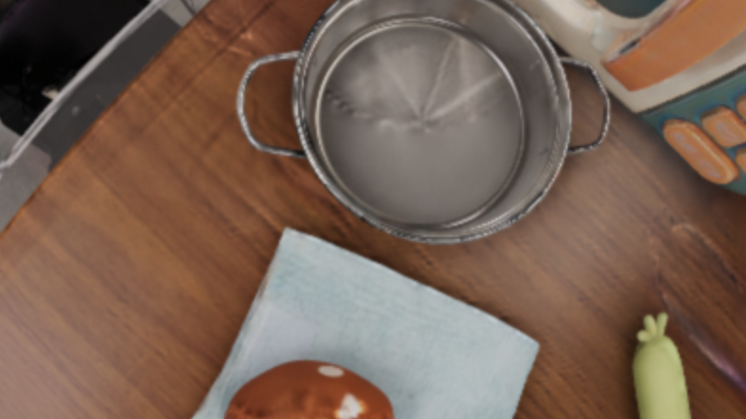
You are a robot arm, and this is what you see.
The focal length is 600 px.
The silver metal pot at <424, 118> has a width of four inches.
